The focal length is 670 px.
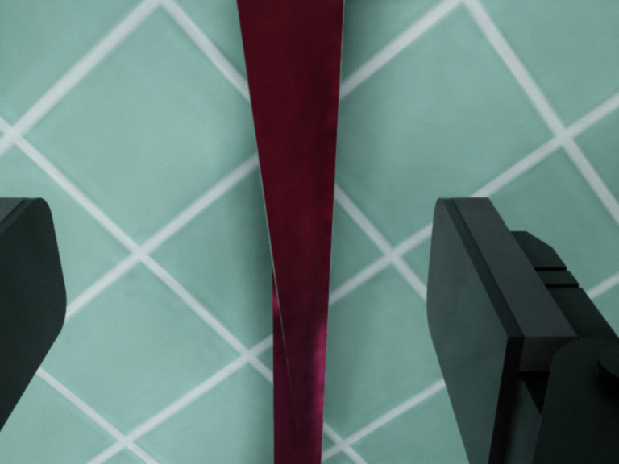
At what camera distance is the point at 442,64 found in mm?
138

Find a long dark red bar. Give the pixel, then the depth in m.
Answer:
(302, 90), 0.117 m

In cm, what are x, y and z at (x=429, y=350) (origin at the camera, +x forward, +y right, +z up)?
(17.0, 3.0, -3.0)

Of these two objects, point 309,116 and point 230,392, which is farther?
point 230,392

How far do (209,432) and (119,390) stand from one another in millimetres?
27

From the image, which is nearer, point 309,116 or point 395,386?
point 309,116

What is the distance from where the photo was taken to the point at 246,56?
0.115 metres

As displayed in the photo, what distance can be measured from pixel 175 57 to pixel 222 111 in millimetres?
15

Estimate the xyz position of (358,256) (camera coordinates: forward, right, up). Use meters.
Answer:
(0.159, 0.012, -0.006)

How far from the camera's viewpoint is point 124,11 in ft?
0.442

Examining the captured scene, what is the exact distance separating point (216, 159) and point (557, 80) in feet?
0.244

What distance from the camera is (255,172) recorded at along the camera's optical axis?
0.150 m

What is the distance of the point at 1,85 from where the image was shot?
0.142 meters

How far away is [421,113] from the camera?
143 mm

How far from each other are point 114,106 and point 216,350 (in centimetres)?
6.7

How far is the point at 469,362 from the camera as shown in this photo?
3.07 inches

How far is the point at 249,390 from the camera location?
0.178 m

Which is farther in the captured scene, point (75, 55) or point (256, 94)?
point (75, 55)
